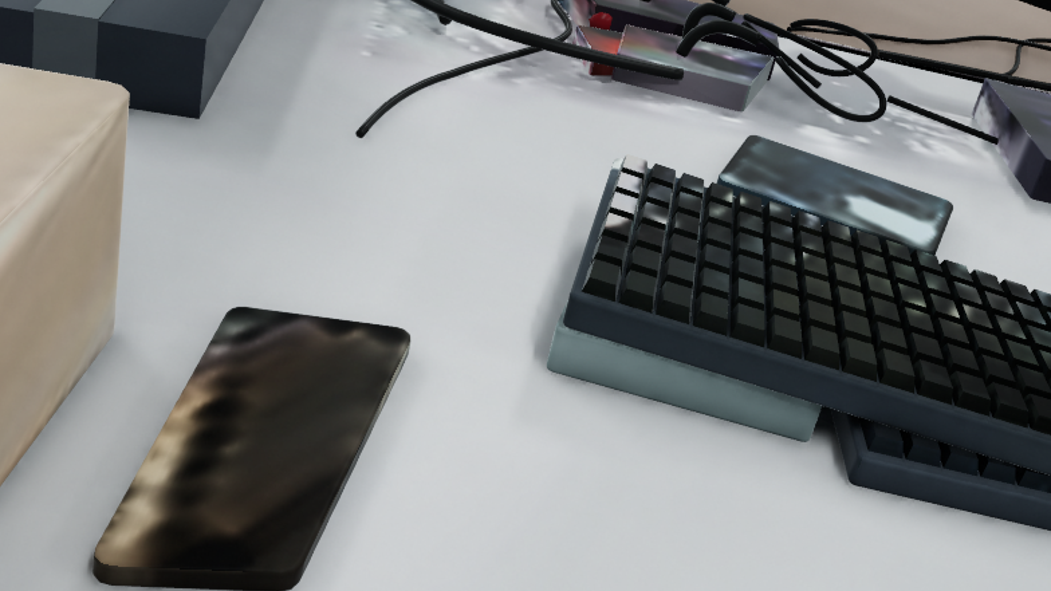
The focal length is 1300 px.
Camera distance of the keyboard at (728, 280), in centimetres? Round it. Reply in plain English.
Looks like 51cm.
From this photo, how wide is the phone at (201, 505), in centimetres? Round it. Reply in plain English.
Just about 6cm.
